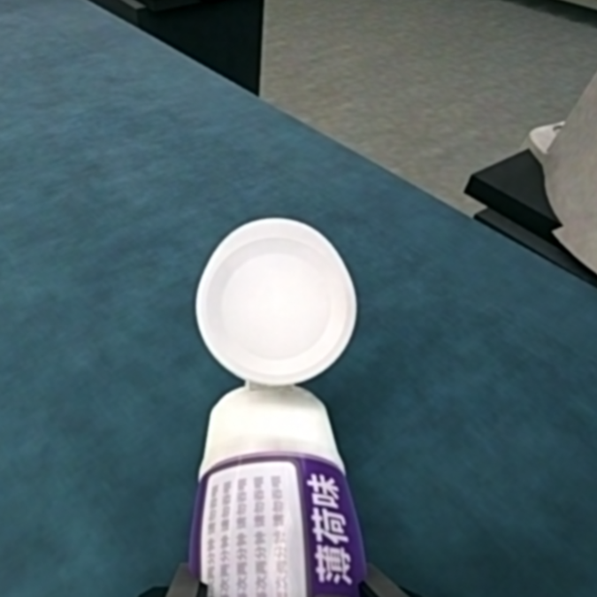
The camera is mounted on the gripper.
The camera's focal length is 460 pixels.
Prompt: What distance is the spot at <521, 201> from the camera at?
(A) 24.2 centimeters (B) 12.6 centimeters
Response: (A)

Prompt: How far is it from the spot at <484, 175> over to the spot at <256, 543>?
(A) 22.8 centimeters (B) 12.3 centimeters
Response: (A)

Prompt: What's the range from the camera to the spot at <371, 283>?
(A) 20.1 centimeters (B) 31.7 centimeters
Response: (A)

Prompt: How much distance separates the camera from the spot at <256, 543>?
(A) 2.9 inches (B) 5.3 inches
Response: (A)

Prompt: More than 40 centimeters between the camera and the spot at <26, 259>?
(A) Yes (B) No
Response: (B)

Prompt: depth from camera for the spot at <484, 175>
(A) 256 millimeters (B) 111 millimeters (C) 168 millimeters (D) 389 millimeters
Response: (A)

